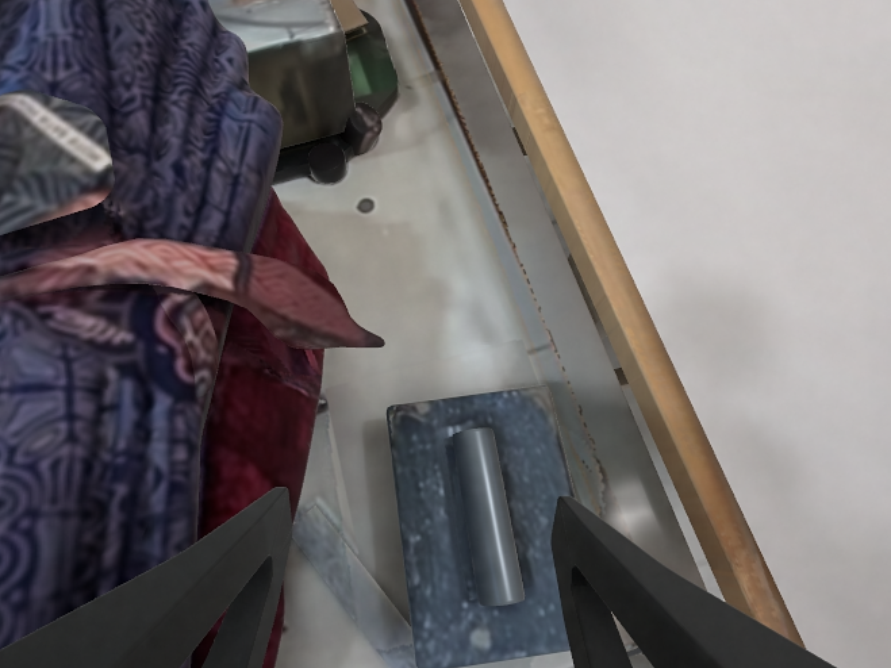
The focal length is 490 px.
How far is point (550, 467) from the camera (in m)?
0.274
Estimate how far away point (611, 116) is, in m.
0.280
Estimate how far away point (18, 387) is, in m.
0.132
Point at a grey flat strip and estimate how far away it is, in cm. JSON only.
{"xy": [392, 640], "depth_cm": 28.2}
